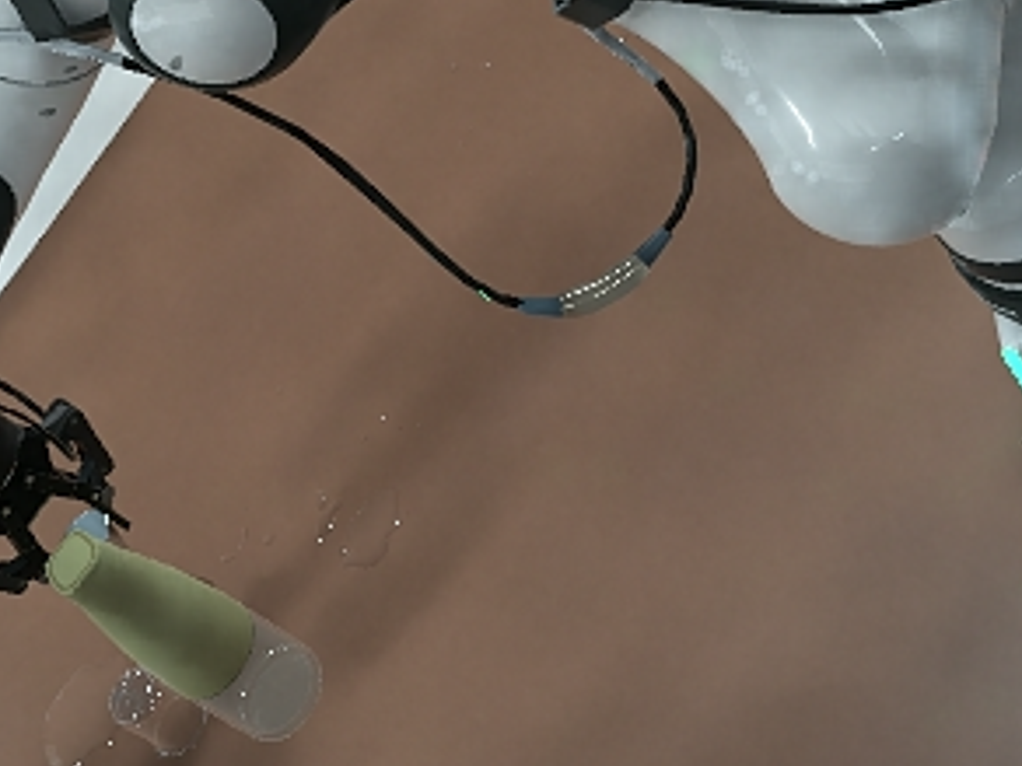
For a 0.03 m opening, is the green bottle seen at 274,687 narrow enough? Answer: no
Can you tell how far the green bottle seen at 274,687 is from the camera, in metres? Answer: 1.55 m
